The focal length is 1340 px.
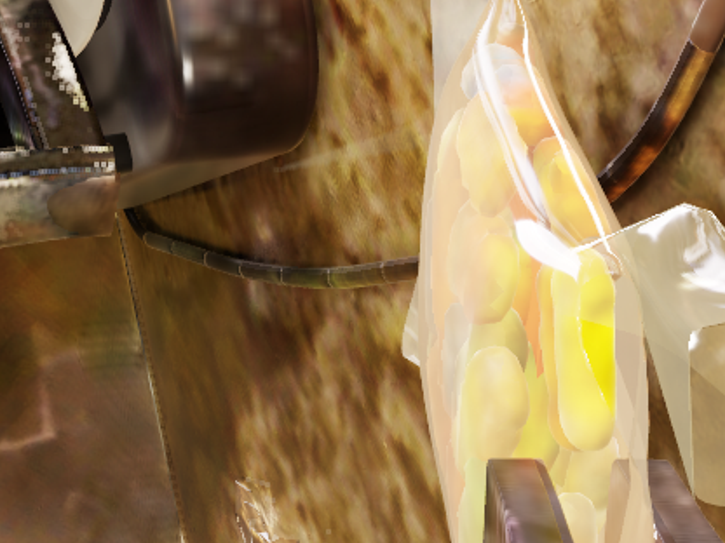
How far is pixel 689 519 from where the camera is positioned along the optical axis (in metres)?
0.15

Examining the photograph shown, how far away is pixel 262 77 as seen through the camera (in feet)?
1.19

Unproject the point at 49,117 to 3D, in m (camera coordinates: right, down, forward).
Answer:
(-0.077, -0.038, 0.328)

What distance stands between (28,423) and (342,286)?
0.788ft

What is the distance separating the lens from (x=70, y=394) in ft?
1.87

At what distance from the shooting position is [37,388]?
56.5 centimetres

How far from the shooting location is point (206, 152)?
37.6cm

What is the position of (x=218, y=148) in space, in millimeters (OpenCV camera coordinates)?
(-40, -35, 375)

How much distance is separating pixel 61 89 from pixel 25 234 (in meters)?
0.04

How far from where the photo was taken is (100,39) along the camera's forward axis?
0.41 meters

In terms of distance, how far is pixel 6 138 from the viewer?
17.91 inches

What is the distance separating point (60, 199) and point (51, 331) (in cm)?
25.9

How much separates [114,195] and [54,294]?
25.7 cm

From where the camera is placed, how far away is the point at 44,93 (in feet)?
1.09

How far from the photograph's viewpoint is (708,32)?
222mm

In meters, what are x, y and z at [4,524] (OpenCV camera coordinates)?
(-0.150, 0.106, 0.554)
